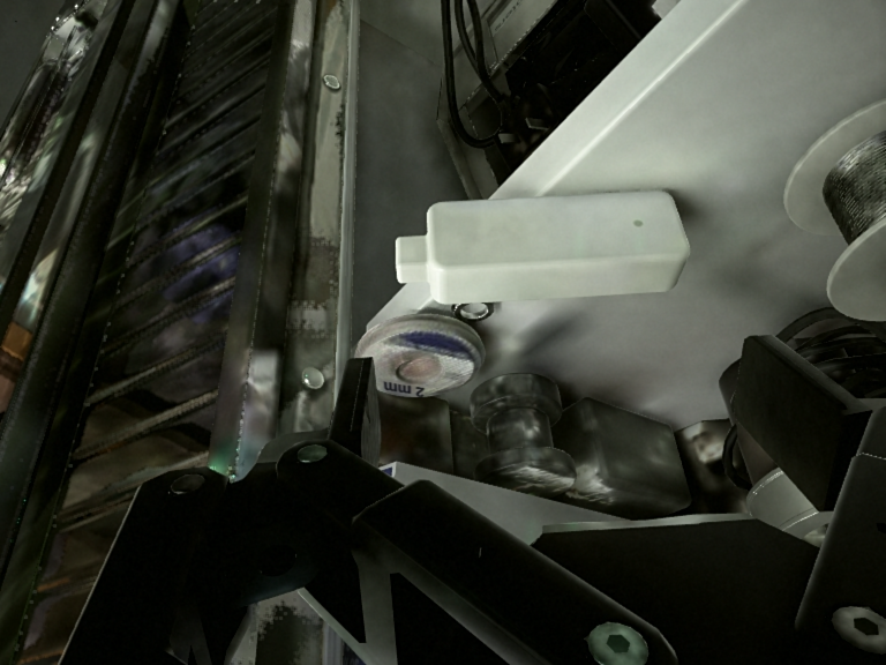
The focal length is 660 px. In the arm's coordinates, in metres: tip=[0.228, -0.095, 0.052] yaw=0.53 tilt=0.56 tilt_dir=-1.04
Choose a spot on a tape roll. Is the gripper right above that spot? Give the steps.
Tape roll: at (449, 352)
Going straight down, the gripper lands at: (535, 286)
Offset right in the image ~ -0.023 m
Offset up in the image ~ -0.053 m
Image right, in the arm's axes = (cos(yaw), sin(yaw)) = (cos(0.53), sin(0.53)) = (0.863, 0.506)
Image up, in the arm's axes = (-sin(yaw), cos(yaw)) = (-0.506, 0.863)
Move = offset right * image right + offset up * image up = -0.023 * (0.863, 0.506) + (-0.053) * (-0.506, 0.863) = (0.007, -0.057) m
Goal = tip + move = (0.228, -0.095) + (0.007, -0.057) = (0.235, -0.152) m
Length of the move = sqrt(0.007**2 + (-0.057)**2) = 0.057 m
Lined up (within 0.02 m)? 0.057 >= 0.02, so no
